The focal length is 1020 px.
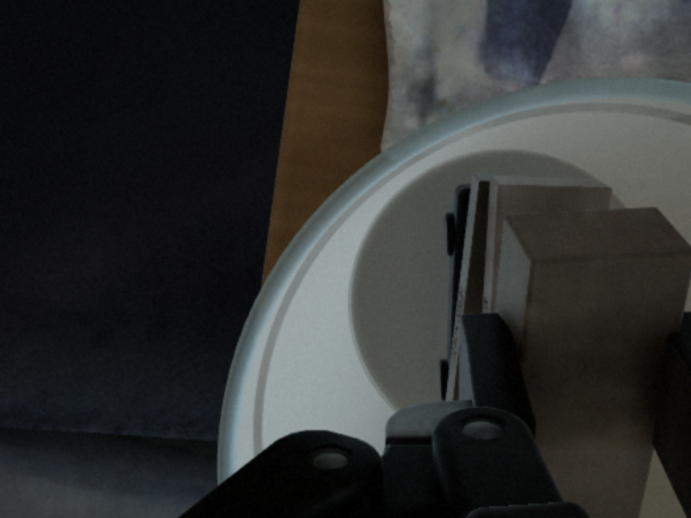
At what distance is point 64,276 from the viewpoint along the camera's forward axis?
833 millimetres

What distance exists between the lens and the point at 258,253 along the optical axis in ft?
2.71

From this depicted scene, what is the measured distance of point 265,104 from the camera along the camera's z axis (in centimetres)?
80.8

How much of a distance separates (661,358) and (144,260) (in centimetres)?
70.6

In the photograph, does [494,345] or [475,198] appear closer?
[494,345]

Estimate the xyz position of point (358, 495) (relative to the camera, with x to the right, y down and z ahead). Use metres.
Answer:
(0.001, 0.026, 0.112)

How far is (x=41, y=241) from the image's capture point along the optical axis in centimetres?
82.9

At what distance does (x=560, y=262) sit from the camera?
0.14m

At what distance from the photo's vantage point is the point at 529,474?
0.11m

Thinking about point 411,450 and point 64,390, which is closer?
point 411,450

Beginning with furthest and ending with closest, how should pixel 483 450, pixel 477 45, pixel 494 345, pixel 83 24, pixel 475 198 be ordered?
pixel 83 24, pixel 477 45, pixel 475 198, pixel 494 345, pixel 483 450

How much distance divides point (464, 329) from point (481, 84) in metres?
0.12

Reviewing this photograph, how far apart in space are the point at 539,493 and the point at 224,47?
0.73 m

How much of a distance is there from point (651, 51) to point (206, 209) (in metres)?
0.60

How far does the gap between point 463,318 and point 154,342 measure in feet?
2.30

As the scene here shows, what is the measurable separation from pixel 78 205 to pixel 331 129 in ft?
1.92

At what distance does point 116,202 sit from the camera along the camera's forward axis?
82.3 centimetres

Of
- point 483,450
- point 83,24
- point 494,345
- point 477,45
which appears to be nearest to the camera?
point 483,450

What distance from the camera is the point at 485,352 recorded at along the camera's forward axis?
0.15 m

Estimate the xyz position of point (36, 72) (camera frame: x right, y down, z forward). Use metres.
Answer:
(-0.244, -0.147, 0.810)

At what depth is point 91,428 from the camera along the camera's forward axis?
33.49 inches

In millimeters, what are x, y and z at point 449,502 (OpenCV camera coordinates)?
(11, 26, 110)
